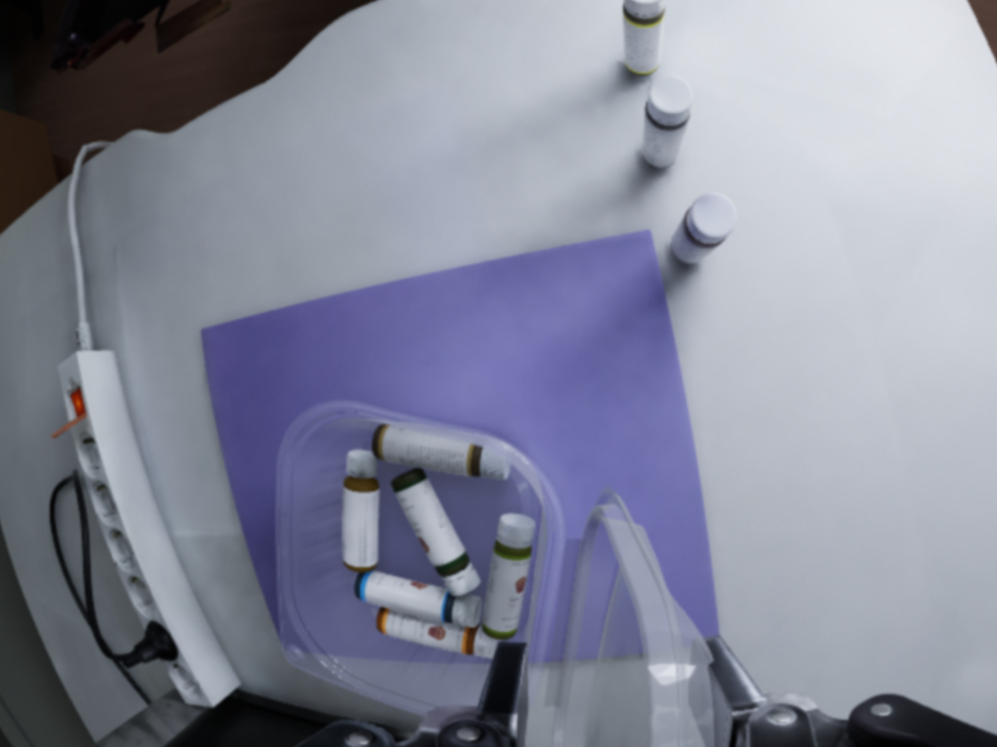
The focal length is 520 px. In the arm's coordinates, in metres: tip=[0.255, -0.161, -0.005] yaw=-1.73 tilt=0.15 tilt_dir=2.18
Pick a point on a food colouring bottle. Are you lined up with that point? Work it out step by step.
Food colouring bottle: pixel (504, 592)
Spot straight below the gripper: (617, 545)
Offset right in the image ~ -0.063 m
Offset up in the image ~ -0.063 m
Image right, in the arm's axes = (cos(yaw), sin(yaw)) = (cos(-1.73), sin(-1.73)) = (-0.159, -0.987)
Image up, in the arm's axes = (-sin(yaw), cos(yaw)) = (0.987, -0.159)
Move = offset right * image right + offset up * image up = -0.063 * (-0.159, -0.987) + (-0.063) * (0.987, -0.159) = (-0.052, 0.072) m
New position = tip + move = (0.255, -0.161) + (-0.052, 0.072) = (0.203, -0.089) m
Length of the move = sqrt((-0.052)**2 + 0.072**2) = 0.089 m
Lined up (within 0.02 m)? 0.089 >= 0.02, so no
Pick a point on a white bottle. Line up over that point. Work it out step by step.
White bottle: pixel (356, 560)
Spot straight below the gripper: (617, 545)
Offset right in the image ~ -0.157 m
Offset up in the image ~ -0.056 m
Image right, in the arm's axes = (cos(yaw), sin(yaw)) = (cos(-1.73), sin(-1.73)) = (-0.159, -0.987)
Image up, in the arm's axes = (-sin(yaw), cos(yaw)) = (0.987, -0.159)
Move = offset right * image right + offset up * image up = -0.157 * (-0.159, -0.987) + (-0.056) * (0.987, -0.159) = (-0.030, 0.164) m
New position = tip + move = (0.255, -0.161) + (-0.030, 0.164) = (0.225, 0.003) m
Length of the move = sqrt((-0.030)**2 + 0.164**2) = 0.167 m
Lined up to begin with (within 0.02 m)? 0.167 >= 0.02, so no
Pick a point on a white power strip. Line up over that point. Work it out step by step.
White power strip: pixel (129, 490)
Spot straight below the gripper: (617, 545)
Offset right in the image ~ -0.392 m
Offset up in the image ~ -0.052 m (measured parallel to the ground, though from here the point appears above the landing spot)
Image right, in the arm's axes = (cos(yaw), sin(yaw)) = (cos(-1.73), sin(-1.73)) = (-0.159, -0.987)
Image up, in the arm's axes = (-sin(yaw), cos(yaw)) = (0.987, -0.159)
Move = offset right * image right + offset up * image up = -0.392 * (-0.159, -0.987) + (-0.052) * (0.987, -0.159) = (0.011, 0.395) m
New position = tip + move = (0.255, -0.161) + (0.011, 0.395) = (0.266, 0.234) m
Length of the move = sqrt(0.011**2 + 0.395**2) = 0.395 m
Lined up to begin with (within 0.02 m)? 0.395 >= 0.02, so no
